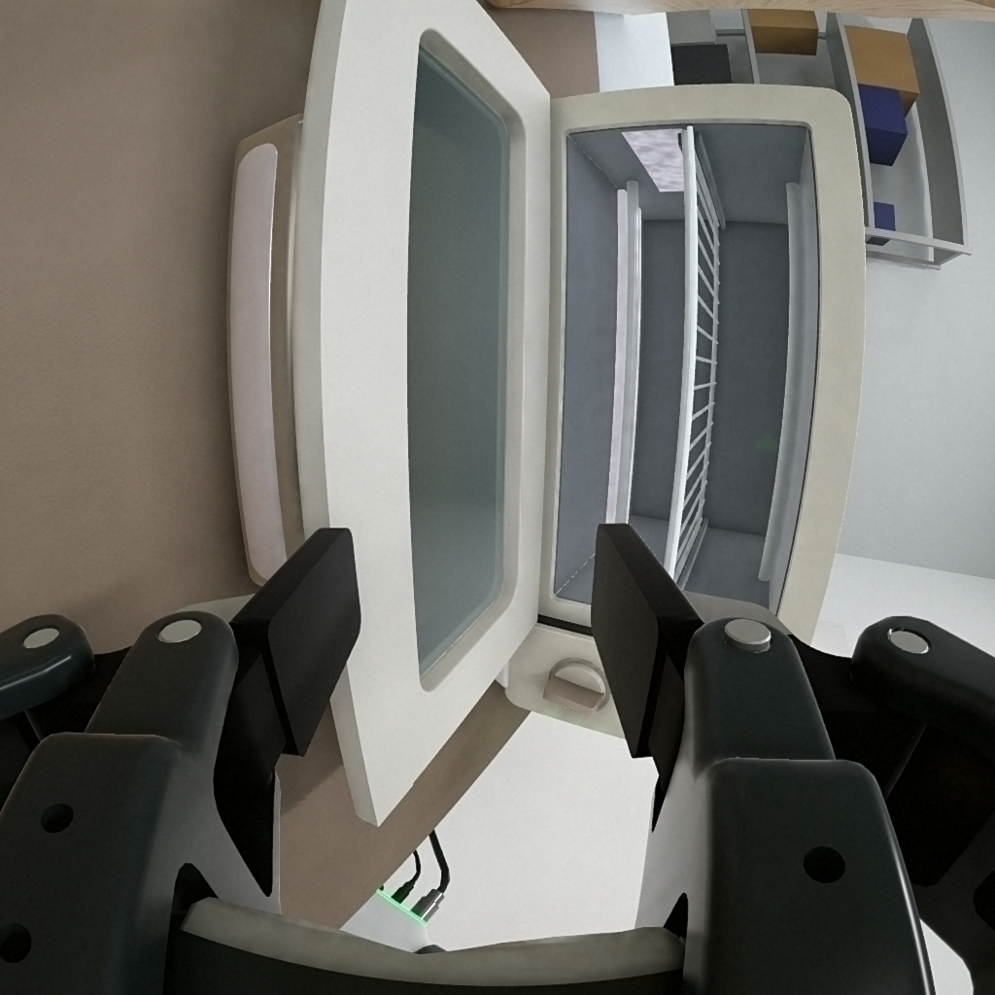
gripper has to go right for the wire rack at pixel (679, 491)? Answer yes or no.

yes

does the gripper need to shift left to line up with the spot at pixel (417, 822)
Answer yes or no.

yes

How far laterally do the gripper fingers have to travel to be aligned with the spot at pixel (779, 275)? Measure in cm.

right: 23.5cm

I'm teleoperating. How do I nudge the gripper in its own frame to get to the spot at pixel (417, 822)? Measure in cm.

left: 4.4cm / down: 21.8cm / forward: 10.6cm

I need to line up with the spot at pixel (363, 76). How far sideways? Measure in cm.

left: 3.0cm

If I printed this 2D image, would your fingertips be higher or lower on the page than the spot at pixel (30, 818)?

higher

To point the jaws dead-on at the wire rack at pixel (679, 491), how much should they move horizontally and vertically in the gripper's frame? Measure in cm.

right: 9.8cm / down: 2.5cm

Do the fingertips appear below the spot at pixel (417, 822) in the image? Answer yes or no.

no

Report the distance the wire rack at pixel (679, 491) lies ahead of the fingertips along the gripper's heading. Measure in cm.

about 15.4cm

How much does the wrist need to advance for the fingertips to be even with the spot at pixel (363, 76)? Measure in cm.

about 3.3cm

